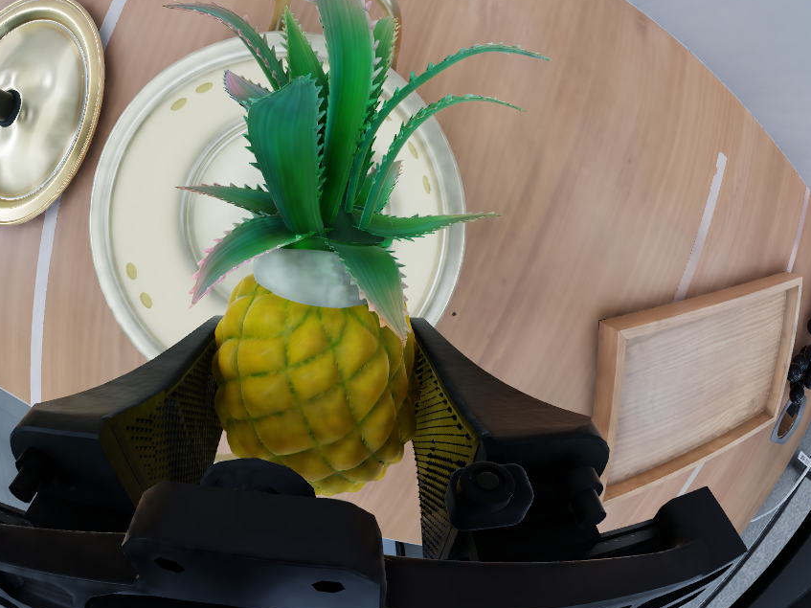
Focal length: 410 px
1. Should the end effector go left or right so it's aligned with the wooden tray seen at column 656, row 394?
right
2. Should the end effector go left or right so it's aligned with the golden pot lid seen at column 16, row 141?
left
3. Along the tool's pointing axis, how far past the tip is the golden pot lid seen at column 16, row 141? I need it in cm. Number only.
12.4
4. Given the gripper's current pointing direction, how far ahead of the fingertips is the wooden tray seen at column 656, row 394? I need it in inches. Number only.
3.3
